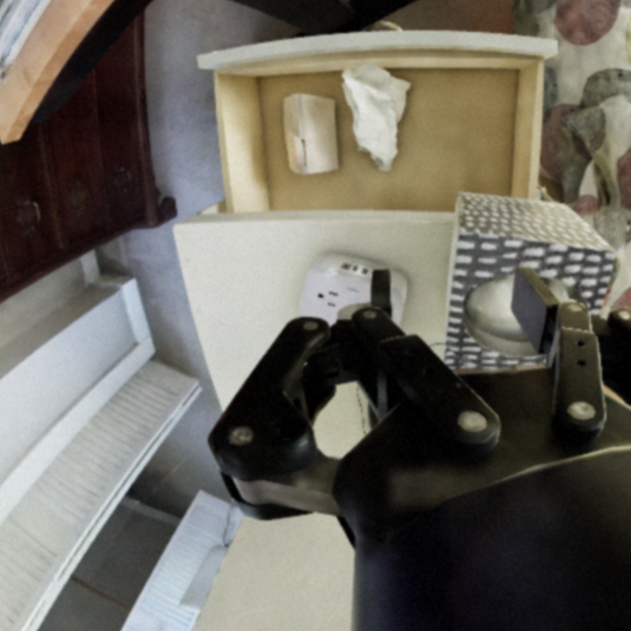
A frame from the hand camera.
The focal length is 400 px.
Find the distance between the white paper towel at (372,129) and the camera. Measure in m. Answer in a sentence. The depth of the white paper towel at (372,129) is 0.447 m.
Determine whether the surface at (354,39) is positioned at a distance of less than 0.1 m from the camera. no
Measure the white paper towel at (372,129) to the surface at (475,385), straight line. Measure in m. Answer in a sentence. The real-world distance between the white paper towel at (372,129) and the surface at (475,385) is approximately 0.430 m.
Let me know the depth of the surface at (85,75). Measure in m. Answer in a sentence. The z-distance from the camera to the surface at (85,75) is 0.369 m.
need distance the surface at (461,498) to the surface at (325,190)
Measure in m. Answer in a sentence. The vector from the surface at (461,498) to the surface at (325,190) has a length of 0.558 m.
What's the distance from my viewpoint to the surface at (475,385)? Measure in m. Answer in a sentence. The surface at (475,385) has a depth from the camera of 0.094 m.
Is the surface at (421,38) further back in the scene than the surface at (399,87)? no
